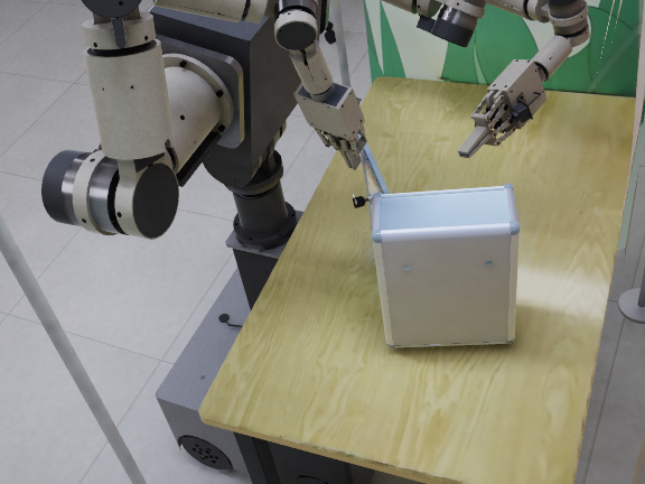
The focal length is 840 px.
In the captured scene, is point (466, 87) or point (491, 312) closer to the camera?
point (491, 312)

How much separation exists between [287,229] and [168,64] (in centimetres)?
54.4

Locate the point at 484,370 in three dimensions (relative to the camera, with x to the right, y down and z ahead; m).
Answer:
(0.265, 0.210, 1.394)

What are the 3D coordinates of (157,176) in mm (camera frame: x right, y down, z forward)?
(-225, -89, 1137)

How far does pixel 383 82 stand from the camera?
2.015m

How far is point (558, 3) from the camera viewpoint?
1422 millimetres

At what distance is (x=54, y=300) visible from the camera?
270.7cm

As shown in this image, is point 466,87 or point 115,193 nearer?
point 115,193

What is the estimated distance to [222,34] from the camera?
1.263 metres

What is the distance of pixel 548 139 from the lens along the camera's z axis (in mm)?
1785

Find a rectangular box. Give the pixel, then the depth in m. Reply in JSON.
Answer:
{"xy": [463, 249], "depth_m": 1.255}

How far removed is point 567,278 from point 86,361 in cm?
154.3

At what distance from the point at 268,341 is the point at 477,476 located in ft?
1.436

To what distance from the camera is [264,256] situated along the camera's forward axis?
1.755 meters

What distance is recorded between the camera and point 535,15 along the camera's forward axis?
1.487m

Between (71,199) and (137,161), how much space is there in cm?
12.4

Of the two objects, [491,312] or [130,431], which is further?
[130,431]

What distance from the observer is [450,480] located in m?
1.263
